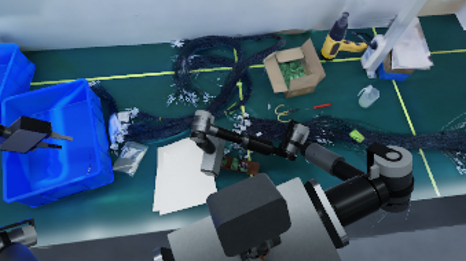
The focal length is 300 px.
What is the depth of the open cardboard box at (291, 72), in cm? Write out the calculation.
True span: about 23.2 cm
Endpoints: (270, 81), (320, 62)
Apparent span = sqrt((320 - 270)^2 + (81 - 62)^2) = 53 px
Distance = focal length * true span / apparent span = 300 * 23.2 / 53 = 131.3 cm
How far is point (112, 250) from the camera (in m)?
1.76
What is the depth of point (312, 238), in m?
0.61
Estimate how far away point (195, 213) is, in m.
1.16
